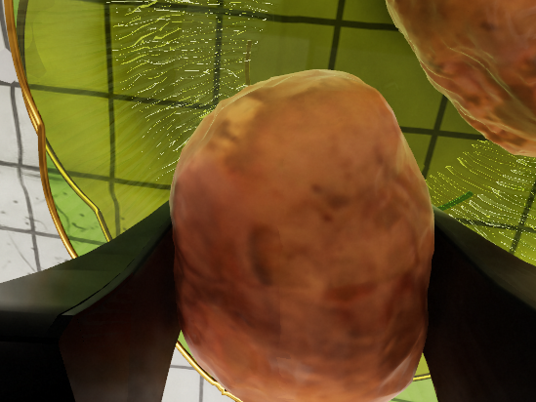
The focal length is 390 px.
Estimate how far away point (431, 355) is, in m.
0.090
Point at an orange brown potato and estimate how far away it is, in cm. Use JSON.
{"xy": [303, 320], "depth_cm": 7.0}
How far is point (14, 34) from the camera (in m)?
0.119
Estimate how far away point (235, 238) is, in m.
0.070
